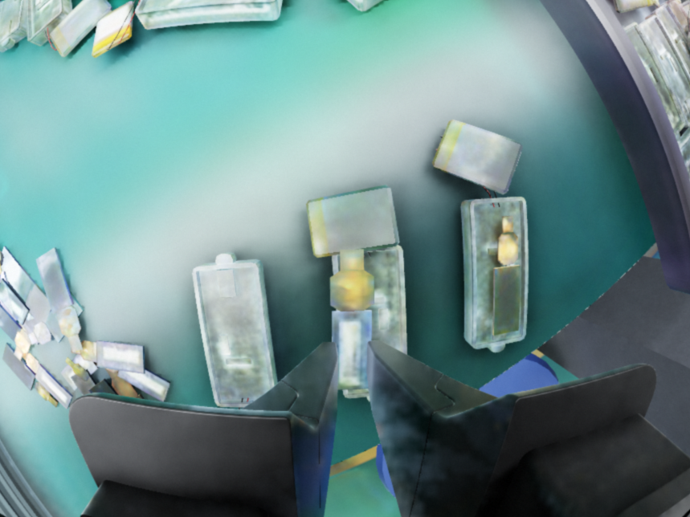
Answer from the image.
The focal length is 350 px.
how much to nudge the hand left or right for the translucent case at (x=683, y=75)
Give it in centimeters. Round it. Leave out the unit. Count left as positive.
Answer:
-19
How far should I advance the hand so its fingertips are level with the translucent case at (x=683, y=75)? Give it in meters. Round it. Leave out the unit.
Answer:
0.02
